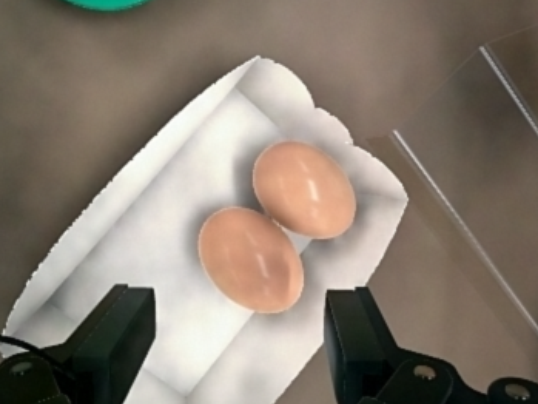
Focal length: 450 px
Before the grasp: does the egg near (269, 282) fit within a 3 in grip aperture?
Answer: Yes.
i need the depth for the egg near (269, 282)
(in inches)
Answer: About 7.9 in.
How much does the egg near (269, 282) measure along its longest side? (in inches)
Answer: About 2.3 in.
